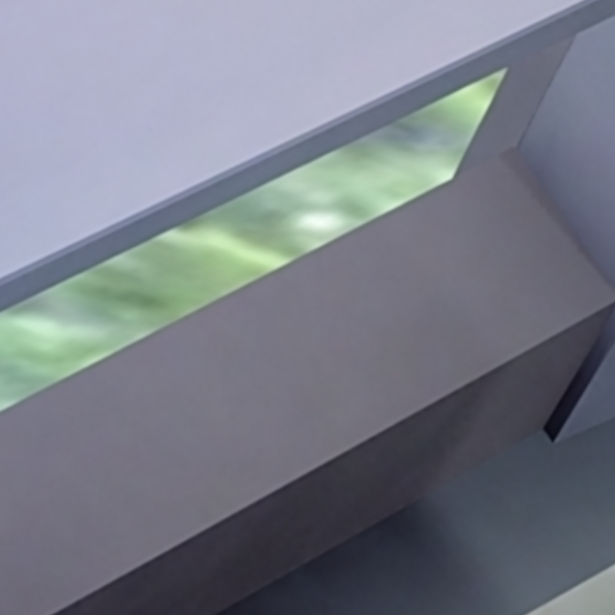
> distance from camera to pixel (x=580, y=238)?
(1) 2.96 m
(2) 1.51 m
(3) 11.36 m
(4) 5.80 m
1
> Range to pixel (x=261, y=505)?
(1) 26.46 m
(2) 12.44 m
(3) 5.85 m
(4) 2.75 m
4
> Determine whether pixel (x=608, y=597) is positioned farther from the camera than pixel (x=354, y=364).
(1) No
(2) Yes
1
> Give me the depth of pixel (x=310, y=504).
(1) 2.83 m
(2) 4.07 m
1
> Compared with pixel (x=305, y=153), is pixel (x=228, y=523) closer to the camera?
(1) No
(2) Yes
1
